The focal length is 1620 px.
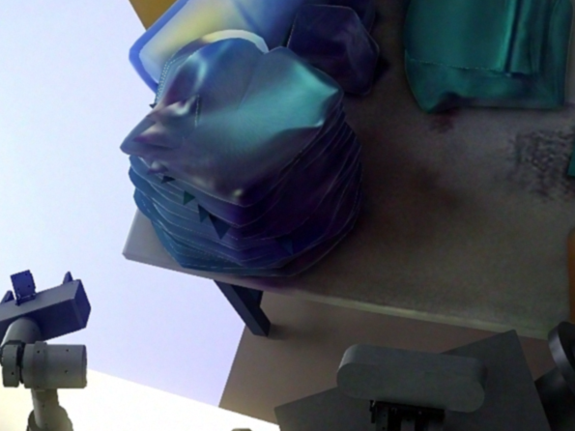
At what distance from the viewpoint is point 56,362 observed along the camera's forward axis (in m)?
1.94

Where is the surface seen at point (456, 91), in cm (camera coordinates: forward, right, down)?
(259.7, 27.1, -19.9)

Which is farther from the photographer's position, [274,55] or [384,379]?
[274,55]

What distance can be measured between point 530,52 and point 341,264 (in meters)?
0.46

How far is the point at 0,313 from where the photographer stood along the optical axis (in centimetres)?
212.4

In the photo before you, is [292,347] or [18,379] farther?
[292,347]

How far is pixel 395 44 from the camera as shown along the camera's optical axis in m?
2.69

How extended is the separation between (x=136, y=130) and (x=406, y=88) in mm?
508

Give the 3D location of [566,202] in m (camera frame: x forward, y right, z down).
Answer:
(2.568, 0.443, -0.021)

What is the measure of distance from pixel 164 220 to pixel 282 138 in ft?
0.93

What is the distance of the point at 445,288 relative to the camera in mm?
2555

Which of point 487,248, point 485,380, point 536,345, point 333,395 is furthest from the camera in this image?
point 536,345

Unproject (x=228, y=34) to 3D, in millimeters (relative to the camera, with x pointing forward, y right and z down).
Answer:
(2477, -90, -277)

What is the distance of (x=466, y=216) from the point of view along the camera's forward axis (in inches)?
101.77

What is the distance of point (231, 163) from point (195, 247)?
0.26 metres

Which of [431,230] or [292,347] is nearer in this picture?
[431,230]

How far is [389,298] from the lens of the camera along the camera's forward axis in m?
2.56

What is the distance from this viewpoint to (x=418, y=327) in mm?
3301

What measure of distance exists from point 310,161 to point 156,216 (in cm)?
28.7

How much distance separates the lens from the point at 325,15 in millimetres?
2577

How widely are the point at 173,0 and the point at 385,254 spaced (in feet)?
3.01

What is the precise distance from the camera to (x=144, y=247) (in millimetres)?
2650

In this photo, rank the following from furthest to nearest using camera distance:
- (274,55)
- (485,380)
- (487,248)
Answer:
(487,248) > (274,55) > (485,380)
